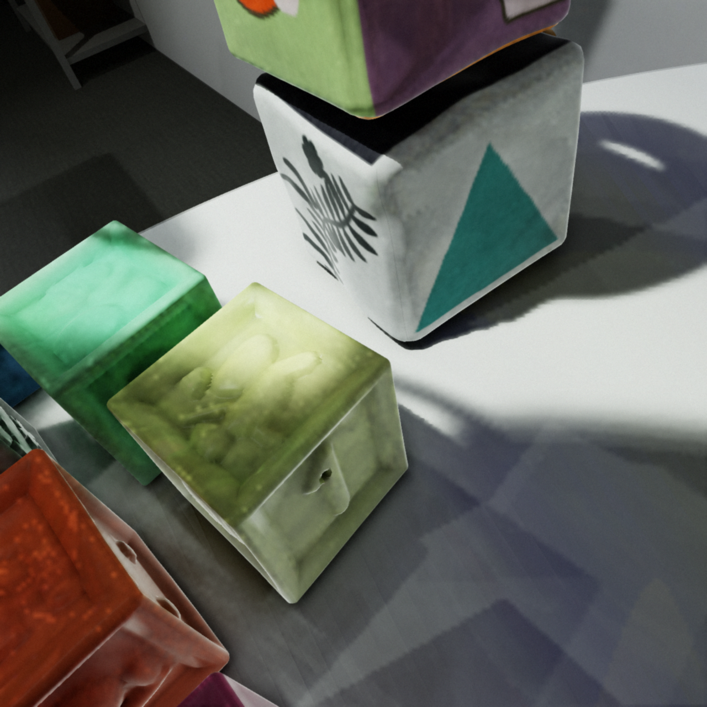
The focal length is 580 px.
Input: Which one is deeper in the image, the yellow-green building block at 293,400 or point 367,500?
Output: The more distant is point 367,500.
Input: Which one is deeper in the image, point 525,412 or point 377,90?
Output: The more distant is point 525,412.
Input: What's the camera's distance to point 161,393?
Output: It's roughly 5.9 inches from the lens.
Input: Along the viewing direction, how far away is point 249,413?
Output: 5.4 inches from the camera.
Input: Would you say point 548,624 lies more than 9 inches from where the camera is?
Output: nope
Input: Work out how far point 161,393 is from the yellow-green building block at 293,400.
Output: Around 1.4 inches, point to point.
Input: Checking: how far is point 643,641 from my camera right now?
Output: Depth: 5.5 inches.
